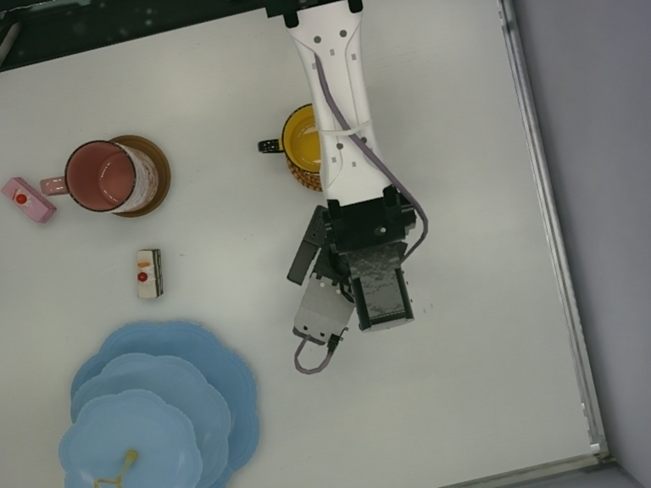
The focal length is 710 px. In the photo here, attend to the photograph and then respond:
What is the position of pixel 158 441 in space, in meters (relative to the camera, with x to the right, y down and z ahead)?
(-0.189, 0.224, 0.808)

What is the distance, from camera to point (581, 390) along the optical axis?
1045 mm

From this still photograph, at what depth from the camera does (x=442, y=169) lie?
3.243ft

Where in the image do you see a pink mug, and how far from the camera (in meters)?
(105, 174), 0.978 meters

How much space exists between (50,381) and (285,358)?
333mm

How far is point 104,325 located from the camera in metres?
1.003

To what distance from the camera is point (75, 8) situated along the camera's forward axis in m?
0.980

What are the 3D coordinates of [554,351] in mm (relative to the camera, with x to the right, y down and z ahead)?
(321, 150, 1000)

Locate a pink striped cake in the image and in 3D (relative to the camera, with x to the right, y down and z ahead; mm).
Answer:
[38, 202], at (-386, -56, 961)

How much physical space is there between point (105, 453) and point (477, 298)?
0.524m

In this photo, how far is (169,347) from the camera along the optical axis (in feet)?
3.280

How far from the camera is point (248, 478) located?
1013 millimetres

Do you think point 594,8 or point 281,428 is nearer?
point 594,8

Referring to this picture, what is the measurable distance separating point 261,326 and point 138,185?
26.3 cm

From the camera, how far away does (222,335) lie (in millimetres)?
1003

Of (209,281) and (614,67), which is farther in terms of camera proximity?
(209,281)

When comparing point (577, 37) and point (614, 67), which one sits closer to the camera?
point (614, 67)

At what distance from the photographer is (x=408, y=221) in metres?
0.679

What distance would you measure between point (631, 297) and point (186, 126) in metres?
0.613
